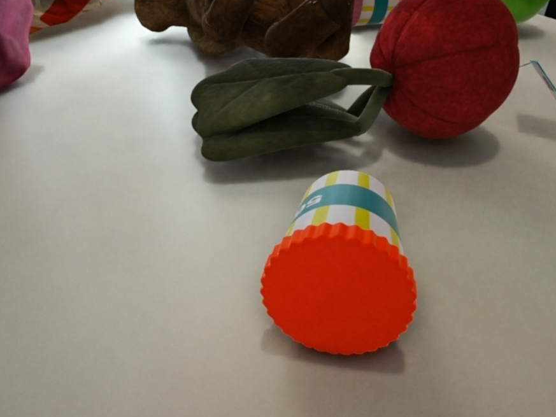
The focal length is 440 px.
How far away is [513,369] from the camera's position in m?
0.128

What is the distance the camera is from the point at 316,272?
0.117 meters

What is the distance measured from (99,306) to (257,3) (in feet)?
0.795

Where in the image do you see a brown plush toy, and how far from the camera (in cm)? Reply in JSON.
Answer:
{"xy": [283, 14], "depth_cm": 30.5}

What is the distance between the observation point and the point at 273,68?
0.218 metres

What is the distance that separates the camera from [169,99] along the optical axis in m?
0.291

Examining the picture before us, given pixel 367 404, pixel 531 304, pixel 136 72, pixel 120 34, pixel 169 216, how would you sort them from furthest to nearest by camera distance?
1. pixel 120 34
2. pixel 136 72
3. pixel 169 216
4. pixel 531 304
5. pixel 367 404

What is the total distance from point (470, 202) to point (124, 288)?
0.490 ft

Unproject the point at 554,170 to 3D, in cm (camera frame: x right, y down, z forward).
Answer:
(13.7, -1.9, 21.3)

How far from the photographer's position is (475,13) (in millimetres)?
191

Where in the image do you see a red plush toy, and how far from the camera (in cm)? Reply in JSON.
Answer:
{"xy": [432, 64], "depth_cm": 19.8}

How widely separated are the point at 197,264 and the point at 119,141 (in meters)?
0.115

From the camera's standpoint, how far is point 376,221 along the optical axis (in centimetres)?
12.5

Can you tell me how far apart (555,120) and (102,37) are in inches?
14.85

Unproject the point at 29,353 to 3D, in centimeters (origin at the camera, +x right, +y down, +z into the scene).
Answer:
(-7.7, 4.5, 13.7)

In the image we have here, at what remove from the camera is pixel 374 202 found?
0.136 m

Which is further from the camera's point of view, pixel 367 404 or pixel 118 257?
pixel 118 257

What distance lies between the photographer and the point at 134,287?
0.517ft

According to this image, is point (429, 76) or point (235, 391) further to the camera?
point (429, 76)
